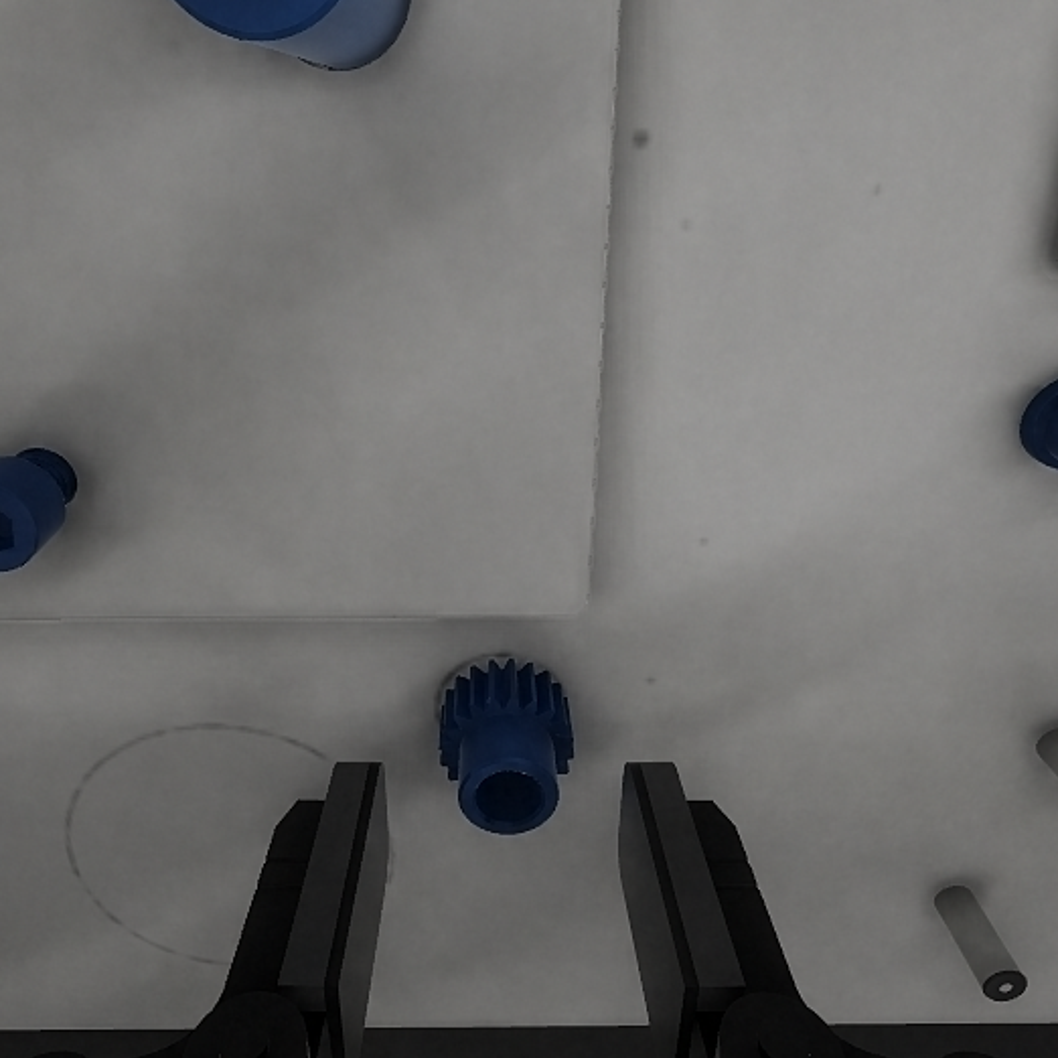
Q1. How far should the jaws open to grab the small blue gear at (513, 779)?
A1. About 22 millimetres.

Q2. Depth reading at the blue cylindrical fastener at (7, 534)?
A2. It's 107 millimetres away.

